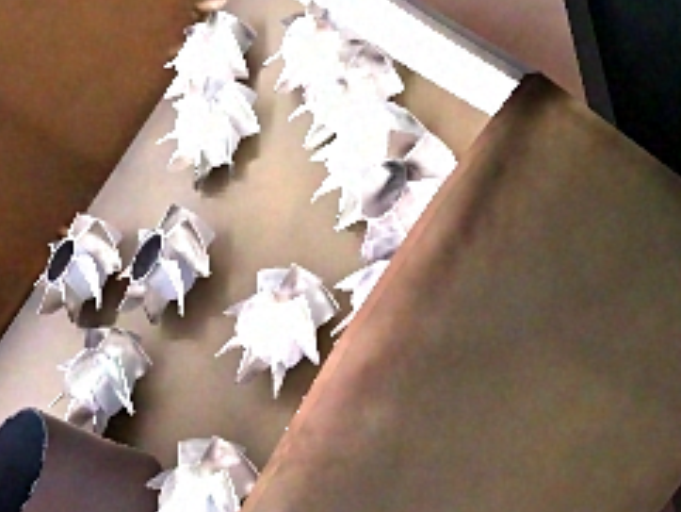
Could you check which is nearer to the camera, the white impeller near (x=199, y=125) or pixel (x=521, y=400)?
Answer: pixel (x=521, y=400)
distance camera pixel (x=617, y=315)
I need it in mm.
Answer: 412
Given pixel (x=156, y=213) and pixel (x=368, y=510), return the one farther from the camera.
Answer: pixel (x=156, y=213)
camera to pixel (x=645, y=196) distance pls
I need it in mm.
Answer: 401
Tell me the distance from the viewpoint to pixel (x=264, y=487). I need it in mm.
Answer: 384
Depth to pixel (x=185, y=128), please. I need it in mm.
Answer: 691
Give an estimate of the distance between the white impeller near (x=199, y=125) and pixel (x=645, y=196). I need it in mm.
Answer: 315
